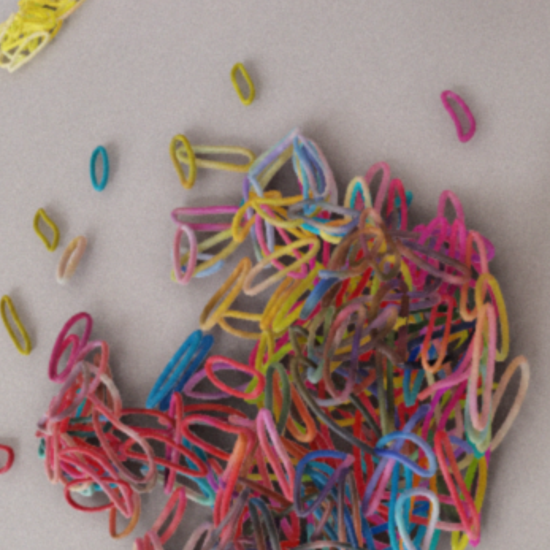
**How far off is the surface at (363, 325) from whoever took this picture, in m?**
0.113 meters

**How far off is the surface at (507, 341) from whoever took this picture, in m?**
0.118 meters

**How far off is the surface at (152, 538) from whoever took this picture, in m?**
0.128 meters

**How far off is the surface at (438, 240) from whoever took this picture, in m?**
0.126 meters

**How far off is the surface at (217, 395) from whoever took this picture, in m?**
0.134 meters

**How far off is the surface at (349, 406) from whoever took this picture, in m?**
0.116 meters

